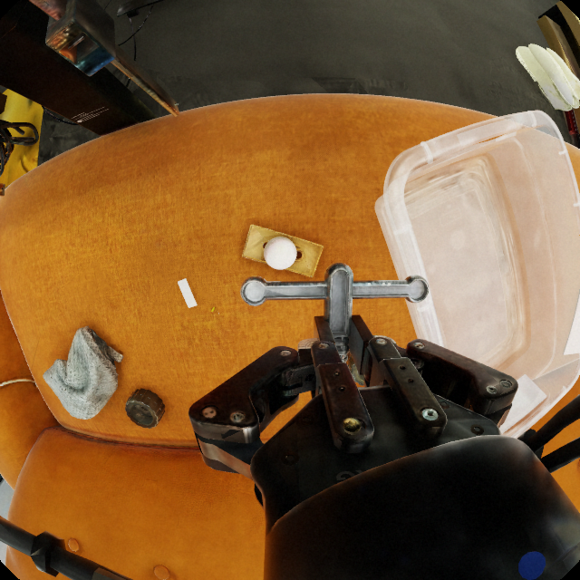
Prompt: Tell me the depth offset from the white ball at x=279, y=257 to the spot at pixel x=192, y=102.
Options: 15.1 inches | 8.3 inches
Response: 15.1 inches

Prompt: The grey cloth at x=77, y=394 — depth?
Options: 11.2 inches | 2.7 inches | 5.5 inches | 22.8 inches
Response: 11.2 inches

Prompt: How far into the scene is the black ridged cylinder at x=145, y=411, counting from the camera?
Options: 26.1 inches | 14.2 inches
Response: 14.2 inches

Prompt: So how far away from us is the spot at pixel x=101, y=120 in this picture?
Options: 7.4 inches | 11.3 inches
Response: 11.3 inches

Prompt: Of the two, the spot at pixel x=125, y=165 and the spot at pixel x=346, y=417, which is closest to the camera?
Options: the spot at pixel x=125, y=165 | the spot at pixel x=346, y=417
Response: the spot at pixel x=346, y=417

